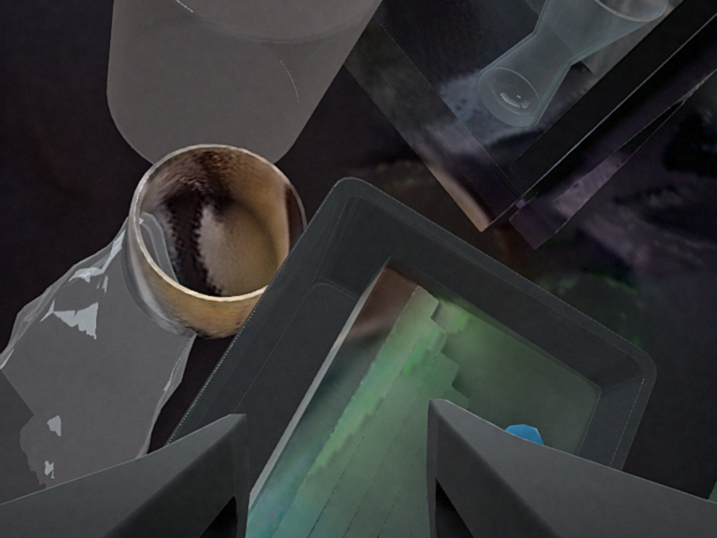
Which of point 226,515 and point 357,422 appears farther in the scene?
point 357,422

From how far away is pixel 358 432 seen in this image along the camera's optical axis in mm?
283

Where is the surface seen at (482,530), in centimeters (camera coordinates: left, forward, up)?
(-1.3, 8.9, -2.7)

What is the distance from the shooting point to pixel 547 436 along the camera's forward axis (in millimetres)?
311

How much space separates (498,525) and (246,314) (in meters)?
0.22

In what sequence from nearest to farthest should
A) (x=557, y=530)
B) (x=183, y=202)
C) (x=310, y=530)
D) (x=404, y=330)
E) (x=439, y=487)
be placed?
(x=557, y=530) → (x=439, y=487) → (x=310, y=530) → (x=404, y=330) → (x=183, y=202)

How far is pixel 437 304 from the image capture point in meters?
0.31

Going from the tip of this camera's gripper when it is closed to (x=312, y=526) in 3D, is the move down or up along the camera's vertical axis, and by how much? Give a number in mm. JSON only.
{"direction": "down", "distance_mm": 51}

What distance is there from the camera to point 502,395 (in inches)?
12.24

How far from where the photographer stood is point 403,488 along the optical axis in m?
0.28

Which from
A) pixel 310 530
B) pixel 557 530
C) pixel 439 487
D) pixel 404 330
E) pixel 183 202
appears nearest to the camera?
pixel 557 530

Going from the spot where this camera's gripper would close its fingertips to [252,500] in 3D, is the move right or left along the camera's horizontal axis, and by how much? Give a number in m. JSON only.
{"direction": "left", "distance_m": 0.030}

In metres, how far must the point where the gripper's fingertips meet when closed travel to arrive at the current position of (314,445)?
0.14

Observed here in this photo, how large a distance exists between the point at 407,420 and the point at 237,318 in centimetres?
6.8

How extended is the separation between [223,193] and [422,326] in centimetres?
9.3

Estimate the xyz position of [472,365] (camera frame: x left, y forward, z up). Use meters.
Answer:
(-0.041, 0.312, -0.035)

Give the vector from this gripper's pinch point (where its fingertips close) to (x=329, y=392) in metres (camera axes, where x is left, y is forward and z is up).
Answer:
(0.006, 0.150, -0.013)

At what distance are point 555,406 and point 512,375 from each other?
0.064ft

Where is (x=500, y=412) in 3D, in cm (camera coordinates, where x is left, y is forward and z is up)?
(-5.1, 30.8, -5.1)

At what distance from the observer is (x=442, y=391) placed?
0.30 metres

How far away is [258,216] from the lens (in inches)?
13.13

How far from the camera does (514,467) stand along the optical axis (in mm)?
85

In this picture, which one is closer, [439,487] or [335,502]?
[439,487]

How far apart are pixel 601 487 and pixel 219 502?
0.181 ft

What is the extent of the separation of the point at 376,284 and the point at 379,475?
0.229 feet

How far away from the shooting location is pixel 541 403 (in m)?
0.32

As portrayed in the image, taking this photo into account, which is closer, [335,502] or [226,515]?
[226,515]
